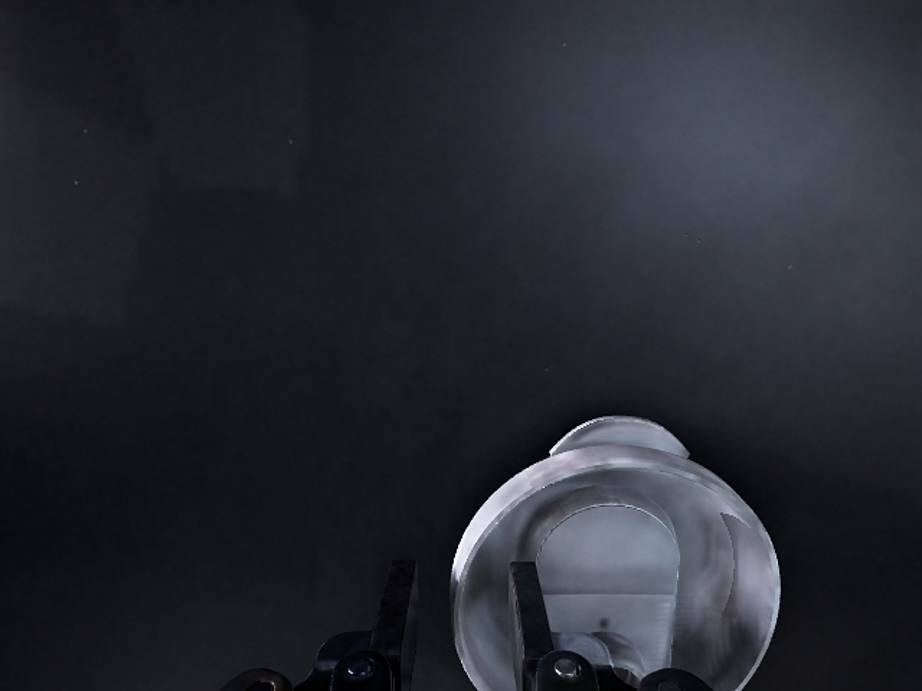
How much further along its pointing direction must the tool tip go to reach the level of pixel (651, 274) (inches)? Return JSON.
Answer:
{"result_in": 0.5}
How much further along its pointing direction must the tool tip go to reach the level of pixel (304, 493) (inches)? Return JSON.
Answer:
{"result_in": 0.4}
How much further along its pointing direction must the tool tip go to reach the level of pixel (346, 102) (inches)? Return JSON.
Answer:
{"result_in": 0.4}
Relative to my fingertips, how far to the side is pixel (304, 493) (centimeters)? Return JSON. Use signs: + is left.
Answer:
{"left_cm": 4.5}
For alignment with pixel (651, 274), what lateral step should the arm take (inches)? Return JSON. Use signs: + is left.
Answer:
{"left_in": -2.0}
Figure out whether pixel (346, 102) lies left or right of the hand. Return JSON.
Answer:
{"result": "left"}
